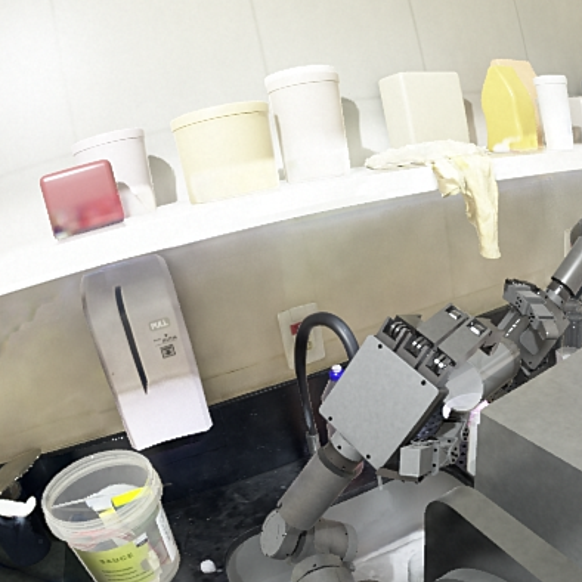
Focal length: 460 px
**Question:** I want to know how far the red box at (67,209) is from the camera.
**Answer:** 47.2 centimetres

**Question:** I want to know how far the cream dish towel at (474,161) is from the camera.
**Answer:** 54.9 centimetres

**Question:** depth of the clear plastic bucket at (135,569)
**Answer:** 56.1 centimetres

**Question:** Check whether the white tub at (319,110) lies at a greater depth than the paper towel dispenser at (167,386). Answer yes or no.
**Answer:** No

**Question:** What distance is pixel (318,565) from the camera at?
**Answer:** 43.7 centimetres

**Question:** Pixel (464,553) and pixel (93,307): which one is nearer to the camera?
**Answer:** Pixel (464,553)

